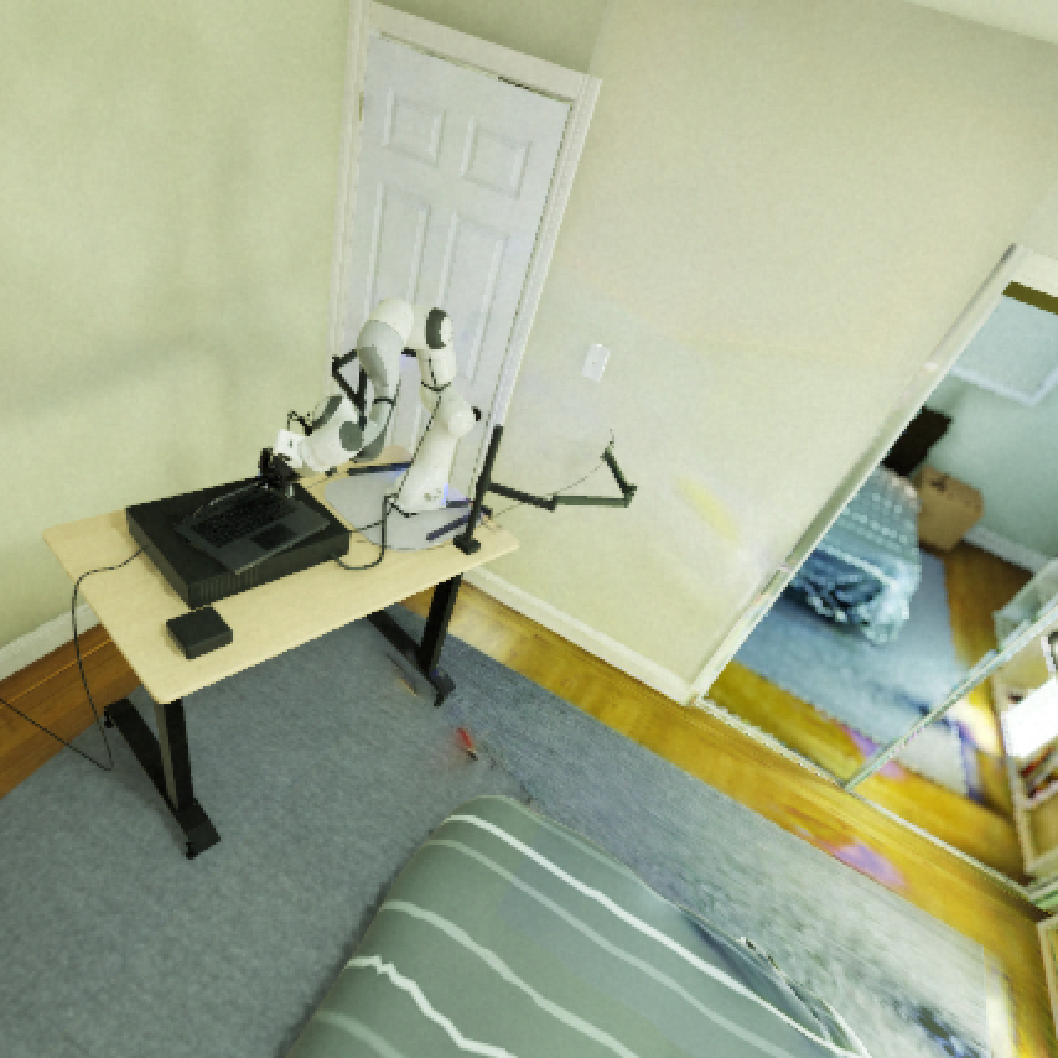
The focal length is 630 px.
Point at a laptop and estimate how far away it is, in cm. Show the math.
Position in the image: (261, 529)
Opposite edges: (232, 492), (267, 557)
Span in the image = sqrt((267 - 232)^2 + (557 - 492)^2) = 74 px
True span ≈ 18.8 cm
Depth = focal length * true span / span in the image = 630 * 18.8 / 74 = 160.1 cm
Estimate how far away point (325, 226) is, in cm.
261.3
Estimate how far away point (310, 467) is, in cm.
146.5
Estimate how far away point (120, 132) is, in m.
1.756
